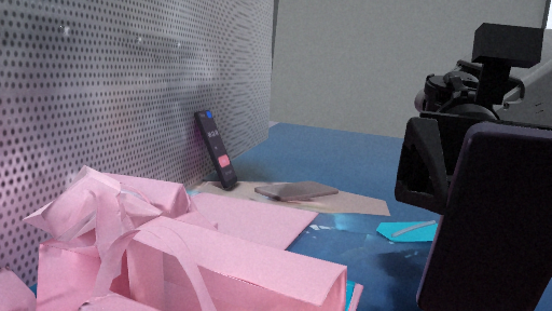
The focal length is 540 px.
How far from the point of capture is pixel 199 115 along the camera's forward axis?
1001 mm

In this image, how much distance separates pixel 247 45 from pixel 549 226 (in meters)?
1.11

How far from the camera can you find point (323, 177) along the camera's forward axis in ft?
3.97

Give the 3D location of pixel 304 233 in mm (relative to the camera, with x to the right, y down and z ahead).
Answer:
(42, 115, 792)

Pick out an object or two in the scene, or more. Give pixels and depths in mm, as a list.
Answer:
- beige paper sheet (344, 205): 973 mm

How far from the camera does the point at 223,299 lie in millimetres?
452

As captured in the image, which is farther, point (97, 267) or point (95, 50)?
point (95, 50)

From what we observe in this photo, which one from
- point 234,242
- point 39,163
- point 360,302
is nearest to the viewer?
point 234,242

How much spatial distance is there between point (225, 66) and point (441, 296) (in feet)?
2.90

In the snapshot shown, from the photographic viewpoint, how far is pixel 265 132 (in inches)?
66.74

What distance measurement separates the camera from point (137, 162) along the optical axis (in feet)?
2.51

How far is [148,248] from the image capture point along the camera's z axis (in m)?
0.44

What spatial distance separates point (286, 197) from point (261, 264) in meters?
0.57

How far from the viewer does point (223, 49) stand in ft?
3.80

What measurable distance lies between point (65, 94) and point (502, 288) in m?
0.46

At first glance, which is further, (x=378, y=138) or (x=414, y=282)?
(x=378, y=138)

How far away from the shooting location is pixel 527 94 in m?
0.51

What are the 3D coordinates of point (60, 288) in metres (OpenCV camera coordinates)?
(-0.177, 0.109, 0.443)
